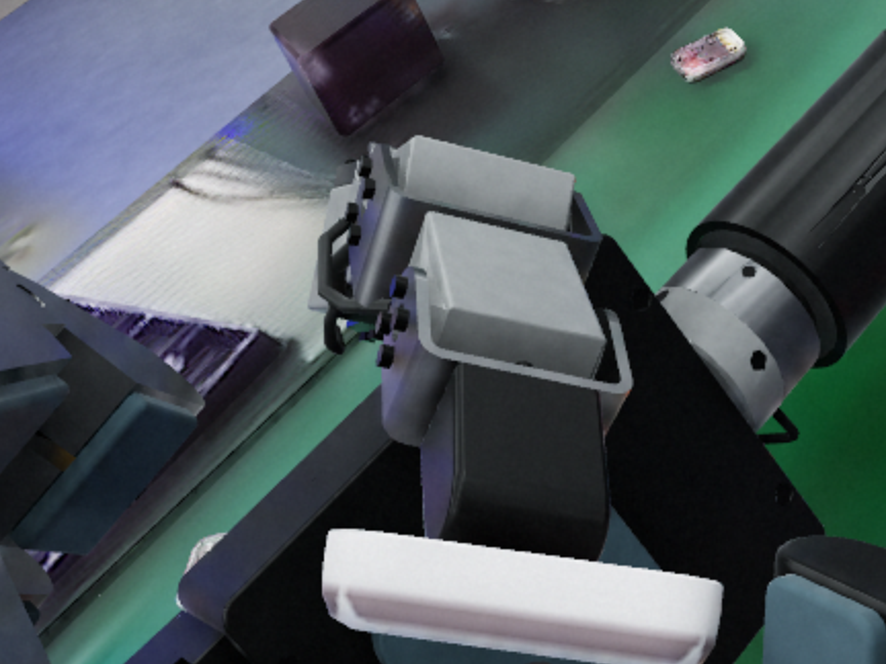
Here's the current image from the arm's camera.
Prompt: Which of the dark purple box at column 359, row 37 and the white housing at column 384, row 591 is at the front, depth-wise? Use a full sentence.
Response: Comparing the dark purple box at column 359, row 37 with the white housing at column 384, row 591, the nearer to the camera is the white housing.

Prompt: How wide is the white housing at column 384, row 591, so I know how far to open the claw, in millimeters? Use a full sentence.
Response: From the image, the width of the white housing at column 384, row 591 is estimated at 12mm.

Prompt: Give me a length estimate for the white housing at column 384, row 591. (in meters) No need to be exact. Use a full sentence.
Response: The true length of the white housing at column 384, row 591, not its pixel size, is 0.05m.

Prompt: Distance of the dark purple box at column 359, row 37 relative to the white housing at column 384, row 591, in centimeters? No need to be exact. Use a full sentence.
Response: The estimated distance from the dark purple box at column 359, row 37 to the white housing at column 384, row 591 is 102cm.

